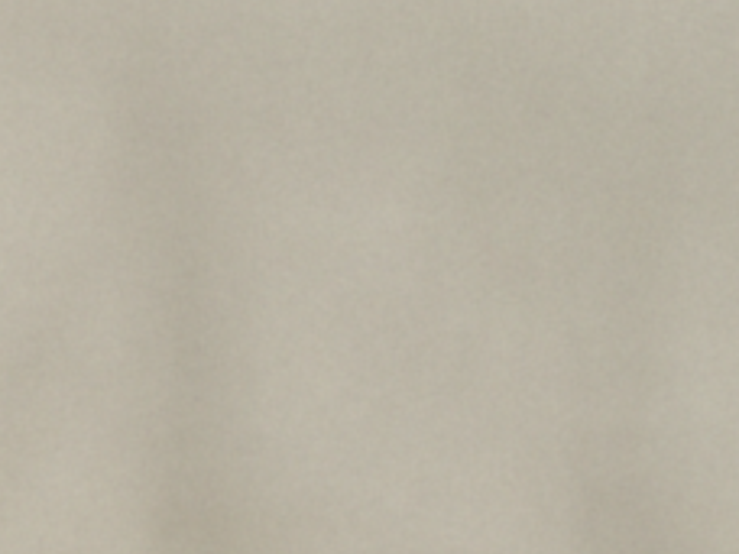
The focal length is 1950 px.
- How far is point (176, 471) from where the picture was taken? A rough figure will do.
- about 0.19 m
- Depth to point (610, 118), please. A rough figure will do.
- about 0.20 m
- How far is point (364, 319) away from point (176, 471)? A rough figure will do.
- about 0.02 m
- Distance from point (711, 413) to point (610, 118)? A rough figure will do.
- about 0.03 m
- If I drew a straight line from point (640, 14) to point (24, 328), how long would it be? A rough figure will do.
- about 0.07 m
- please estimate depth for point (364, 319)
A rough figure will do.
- about 0.19 m
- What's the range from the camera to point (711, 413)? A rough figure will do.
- about 0.19 m
